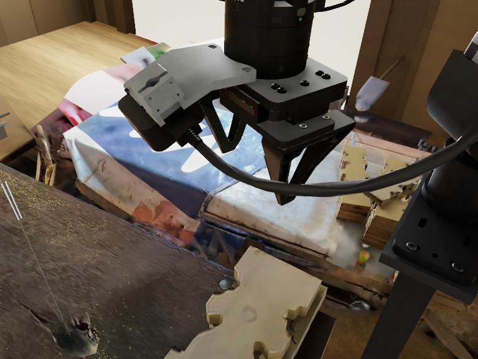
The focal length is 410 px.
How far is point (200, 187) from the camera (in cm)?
104.1
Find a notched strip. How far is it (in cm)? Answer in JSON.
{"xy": [353, 153], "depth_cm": 107.8}
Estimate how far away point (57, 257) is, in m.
0.358
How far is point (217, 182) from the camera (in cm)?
105.3
